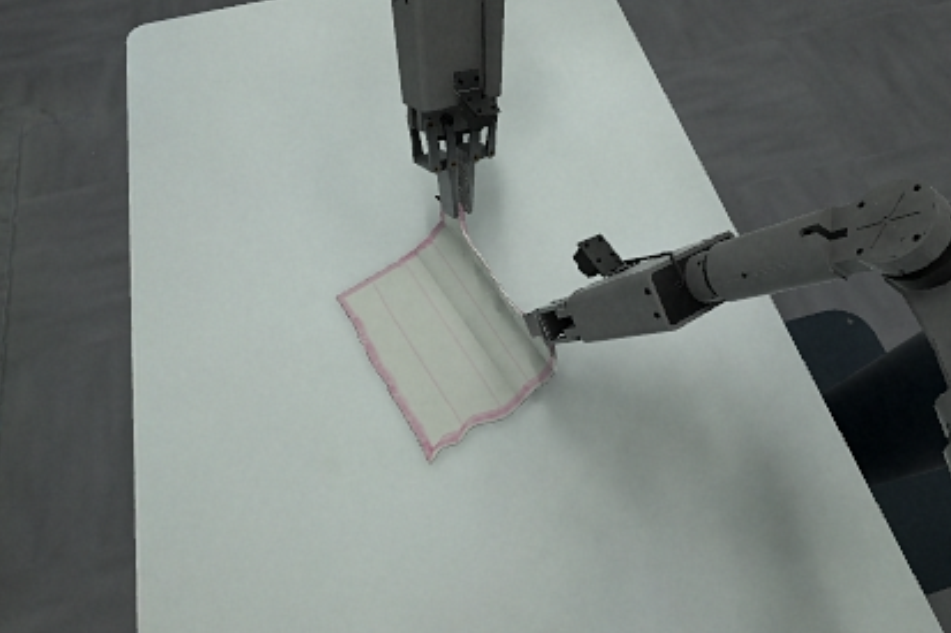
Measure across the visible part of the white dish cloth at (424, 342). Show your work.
True size ≈ 17.0 cm
Endpoints: (377, 374), (503, 291)
Size in pixels = √((503 − 377)² + (374 − 291)²) = 151 px
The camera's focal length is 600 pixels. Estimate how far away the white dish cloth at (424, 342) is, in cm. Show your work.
Distance = focal length × true size ÷ size in pixels = 600 × 17.0 ÷ 151 = 67.5 cm
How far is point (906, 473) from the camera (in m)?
0.784
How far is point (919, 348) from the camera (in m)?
0.668
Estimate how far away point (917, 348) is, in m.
0.673
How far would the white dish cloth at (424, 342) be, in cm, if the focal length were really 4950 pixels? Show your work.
Distance = focal length × true size ÷ size in pixels = 4950 × 17.0 ÷ 151 = 557.3 cm
